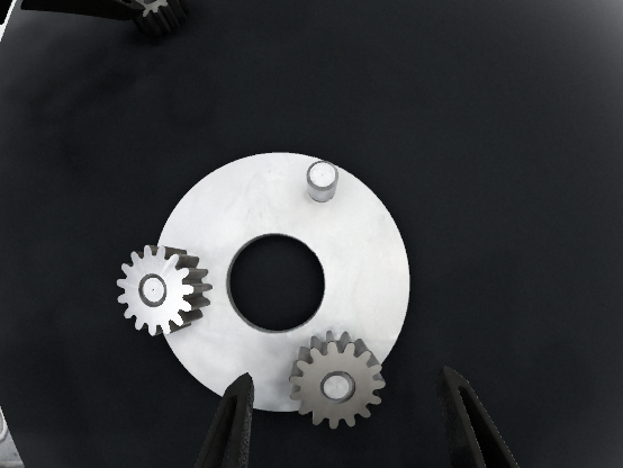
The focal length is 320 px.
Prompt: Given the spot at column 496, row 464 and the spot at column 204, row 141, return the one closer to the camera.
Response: the spot at column 496, row 464

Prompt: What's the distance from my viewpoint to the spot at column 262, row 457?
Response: 6.1 inches

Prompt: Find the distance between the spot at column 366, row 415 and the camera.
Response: 4.9 inches

